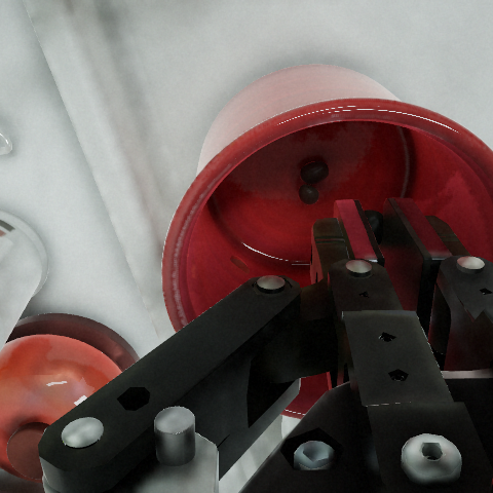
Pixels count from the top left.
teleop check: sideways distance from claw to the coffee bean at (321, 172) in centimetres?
left by 0.7

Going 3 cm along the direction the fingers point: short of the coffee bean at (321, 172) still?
Yes

